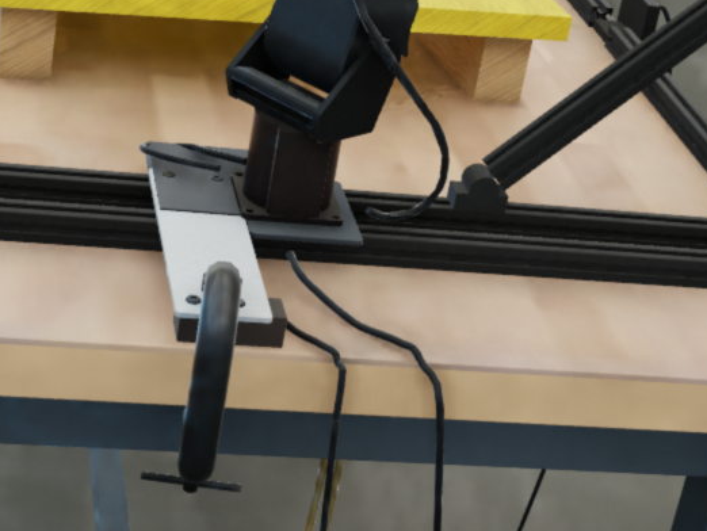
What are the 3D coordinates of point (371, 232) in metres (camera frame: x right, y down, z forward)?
(0.012, -0.021, 1.207)

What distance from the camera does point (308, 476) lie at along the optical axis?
2.373 metres

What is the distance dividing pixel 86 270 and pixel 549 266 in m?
0.303

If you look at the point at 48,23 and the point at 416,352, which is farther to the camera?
the point at 48,23

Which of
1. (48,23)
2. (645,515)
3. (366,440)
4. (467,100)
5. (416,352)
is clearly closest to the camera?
(416,352)

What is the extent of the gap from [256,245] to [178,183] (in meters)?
0.068

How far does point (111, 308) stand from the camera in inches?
43.10

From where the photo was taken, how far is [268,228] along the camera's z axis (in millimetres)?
1172

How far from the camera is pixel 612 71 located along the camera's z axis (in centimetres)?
124.5

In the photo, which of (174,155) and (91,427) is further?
(174,155)

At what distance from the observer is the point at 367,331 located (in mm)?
1115

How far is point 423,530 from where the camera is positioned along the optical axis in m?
2.308

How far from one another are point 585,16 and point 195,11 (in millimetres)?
488

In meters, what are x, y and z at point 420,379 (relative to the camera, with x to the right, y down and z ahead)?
(0.039, 0.066, 1.104)

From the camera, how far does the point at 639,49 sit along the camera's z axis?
1.239 metres

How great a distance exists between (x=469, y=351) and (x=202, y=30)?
1.721ft

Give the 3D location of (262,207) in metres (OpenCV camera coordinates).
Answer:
(-0.057, -0.036, 1.184)

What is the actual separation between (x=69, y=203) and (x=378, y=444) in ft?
0.791

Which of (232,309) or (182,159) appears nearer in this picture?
(232,309)

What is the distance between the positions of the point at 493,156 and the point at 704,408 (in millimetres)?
225

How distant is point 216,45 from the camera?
1.518 metres

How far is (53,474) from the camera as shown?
228.2 centimetres

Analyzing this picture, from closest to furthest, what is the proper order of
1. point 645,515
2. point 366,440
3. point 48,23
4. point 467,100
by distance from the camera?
point 366,440
point 48,23
point 467,100
point 645,515
